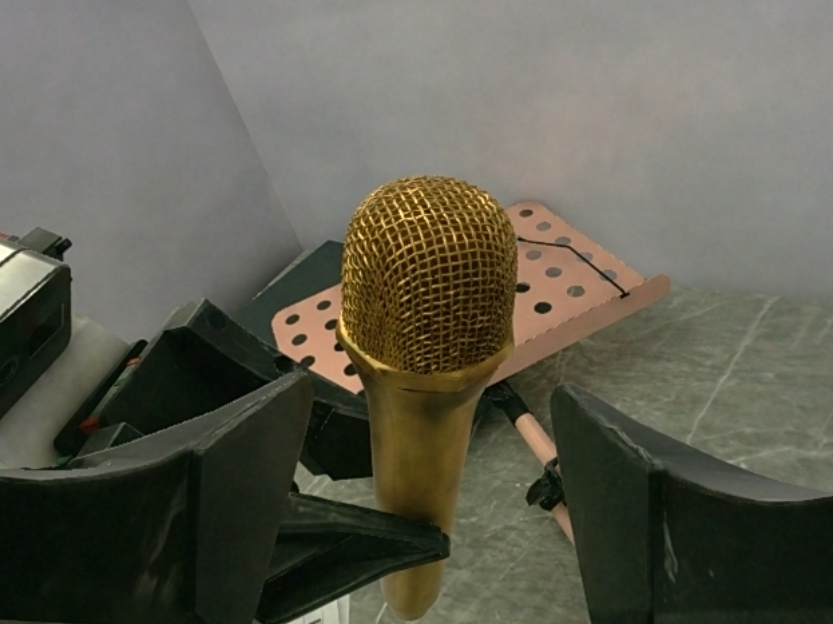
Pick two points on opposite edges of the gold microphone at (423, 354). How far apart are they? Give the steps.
Real span ≈ 4.2 cm
Edge pixels: (343, 347), (502, 362)
Span in the image = √((502 - 343)² + (362 - 347)²) = 160 px
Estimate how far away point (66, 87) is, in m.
0.65
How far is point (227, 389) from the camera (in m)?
0.21
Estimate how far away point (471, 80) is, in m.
0.65
